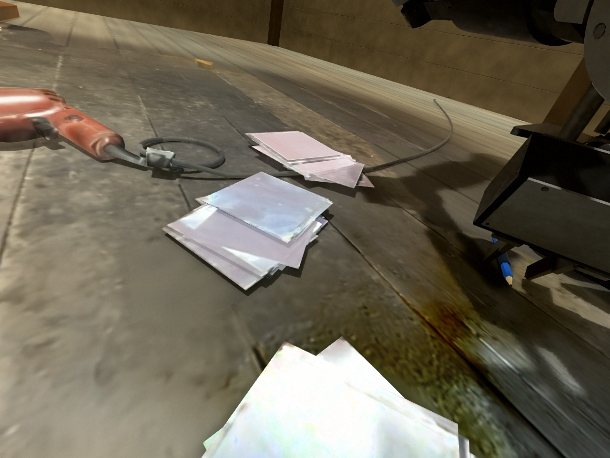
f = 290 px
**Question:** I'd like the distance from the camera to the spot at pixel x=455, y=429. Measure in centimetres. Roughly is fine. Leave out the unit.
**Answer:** 18

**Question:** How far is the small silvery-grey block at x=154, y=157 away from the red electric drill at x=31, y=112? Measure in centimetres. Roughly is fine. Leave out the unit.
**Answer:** 19

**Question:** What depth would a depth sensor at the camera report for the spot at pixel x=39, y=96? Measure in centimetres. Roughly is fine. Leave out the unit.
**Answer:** 40

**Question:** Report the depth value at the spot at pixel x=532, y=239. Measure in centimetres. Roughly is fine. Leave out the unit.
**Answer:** 25

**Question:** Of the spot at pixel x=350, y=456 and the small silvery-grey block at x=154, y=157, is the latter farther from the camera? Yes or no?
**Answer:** Yes.

